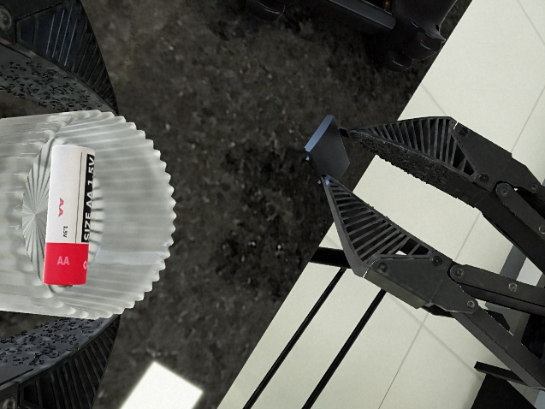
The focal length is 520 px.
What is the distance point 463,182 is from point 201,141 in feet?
0.44

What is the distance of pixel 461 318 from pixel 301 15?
19.1 centimetres

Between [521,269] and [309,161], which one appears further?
[521,269]

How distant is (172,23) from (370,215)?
13.8cm

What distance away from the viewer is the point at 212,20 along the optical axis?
0.28 metres

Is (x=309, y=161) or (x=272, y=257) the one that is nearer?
(x=309, y=161)

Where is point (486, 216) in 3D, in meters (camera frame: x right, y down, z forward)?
(0.112, 0.006, 0.265)

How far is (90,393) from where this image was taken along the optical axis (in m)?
0.16

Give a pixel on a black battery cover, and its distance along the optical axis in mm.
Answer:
(334, 151), 265 mm

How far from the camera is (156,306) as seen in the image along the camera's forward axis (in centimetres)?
26.3

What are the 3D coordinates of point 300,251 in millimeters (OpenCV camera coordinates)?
(17, 28, 303)

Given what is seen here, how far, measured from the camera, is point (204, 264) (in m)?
0.28

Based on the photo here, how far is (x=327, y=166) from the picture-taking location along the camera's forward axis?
266 mm

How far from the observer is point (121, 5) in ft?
0.85

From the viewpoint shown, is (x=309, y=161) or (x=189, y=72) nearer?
(x=309, y=161)

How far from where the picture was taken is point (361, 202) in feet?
0.81

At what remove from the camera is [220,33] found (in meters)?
0.28

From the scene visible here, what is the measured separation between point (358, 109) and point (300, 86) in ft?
0.14
